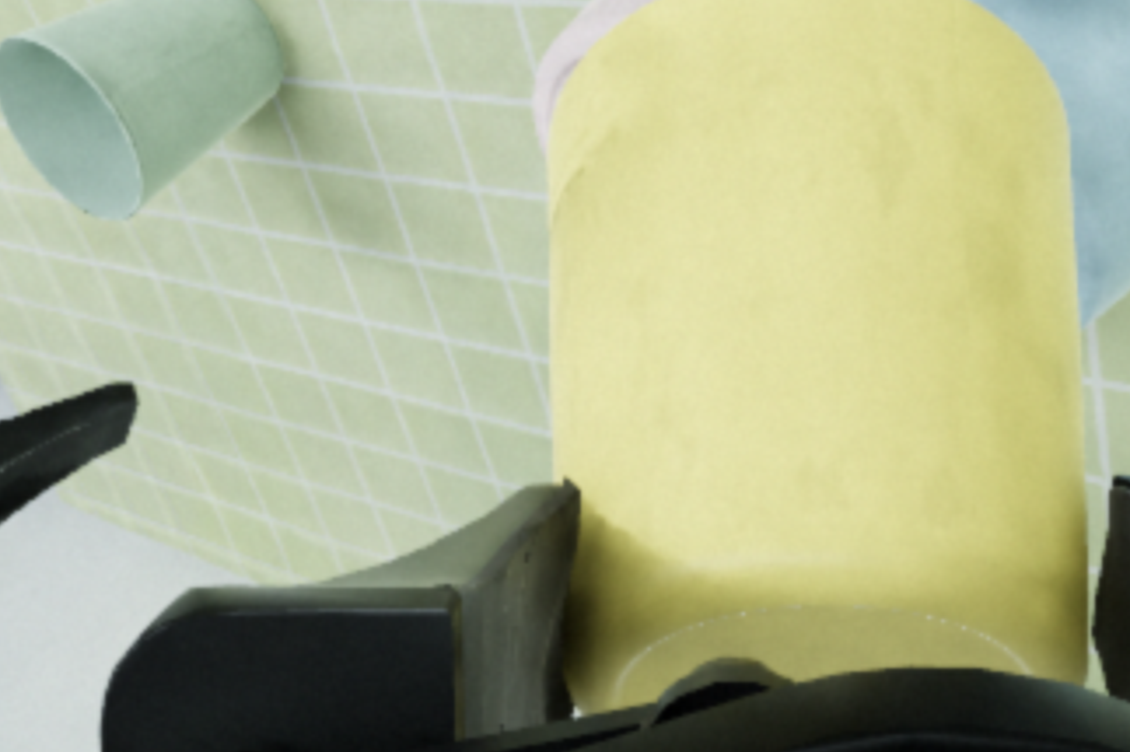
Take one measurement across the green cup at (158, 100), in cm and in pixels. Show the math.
Real size ≈ 6.5 cm
Edges: (84, 10), (202, 153)
Size in pixels = sqrt((202 - 84)^2 + (153 - 10)^2) = 185 px
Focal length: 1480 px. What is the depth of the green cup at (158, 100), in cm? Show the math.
Depth = focal length * real size / size in pixels = 1480 * 6.5 / 185 = 52.0 cm
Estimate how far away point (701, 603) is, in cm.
14.4
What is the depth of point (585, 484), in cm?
16.1
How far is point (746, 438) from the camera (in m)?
0.15
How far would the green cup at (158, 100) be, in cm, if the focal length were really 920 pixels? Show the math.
Depth = focal length * real size / size in pixels = 920 * 6.5 / 185 = 32.3 cm
